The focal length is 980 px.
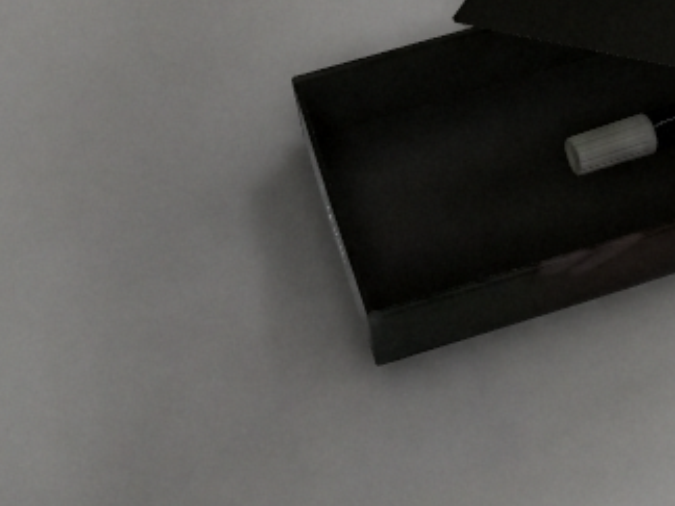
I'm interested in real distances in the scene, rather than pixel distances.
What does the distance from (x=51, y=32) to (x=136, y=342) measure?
14.9 cm

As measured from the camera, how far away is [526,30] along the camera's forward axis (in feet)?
0.66

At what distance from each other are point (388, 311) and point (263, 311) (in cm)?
5.8

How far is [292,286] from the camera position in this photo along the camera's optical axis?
1.074 feet

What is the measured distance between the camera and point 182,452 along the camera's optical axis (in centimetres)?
30.3

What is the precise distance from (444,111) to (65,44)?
0.15 metres

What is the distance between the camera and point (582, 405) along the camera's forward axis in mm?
294

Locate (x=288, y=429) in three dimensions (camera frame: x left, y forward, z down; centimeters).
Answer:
(1.4, 30.2, 5.3)

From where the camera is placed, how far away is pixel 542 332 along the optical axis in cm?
30.8

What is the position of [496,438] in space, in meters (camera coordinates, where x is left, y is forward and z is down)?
(-0.047, 0.292, 0.055)

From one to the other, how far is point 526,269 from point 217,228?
0.11m

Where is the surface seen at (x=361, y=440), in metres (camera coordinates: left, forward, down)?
(-0.007, 0.298, 0.055)

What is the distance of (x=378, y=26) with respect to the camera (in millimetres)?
382

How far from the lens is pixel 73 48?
1.295ft

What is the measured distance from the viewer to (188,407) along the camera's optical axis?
0.31m

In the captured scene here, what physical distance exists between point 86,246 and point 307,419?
0.334 ft

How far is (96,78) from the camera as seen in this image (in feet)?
1.26
